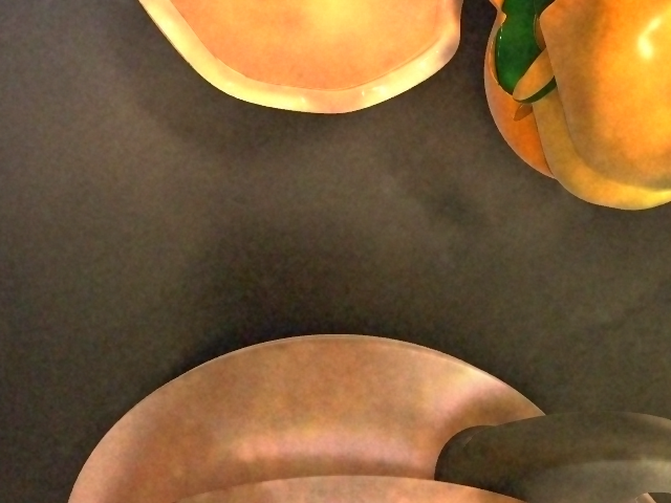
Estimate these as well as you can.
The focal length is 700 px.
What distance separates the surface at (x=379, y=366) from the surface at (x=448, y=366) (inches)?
Around 0.5 in.

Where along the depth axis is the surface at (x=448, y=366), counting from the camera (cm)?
Depth: 11.8 cm.

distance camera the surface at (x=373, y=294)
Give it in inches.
Looks like 5.2 in.

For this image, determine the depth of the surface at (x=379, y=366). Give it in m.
Its depth is about 0.113 m.

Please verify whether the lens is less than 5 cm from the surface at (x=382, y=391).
No.

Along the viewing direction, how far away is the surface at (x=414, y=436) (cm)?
Estimated at 10.0 cm.

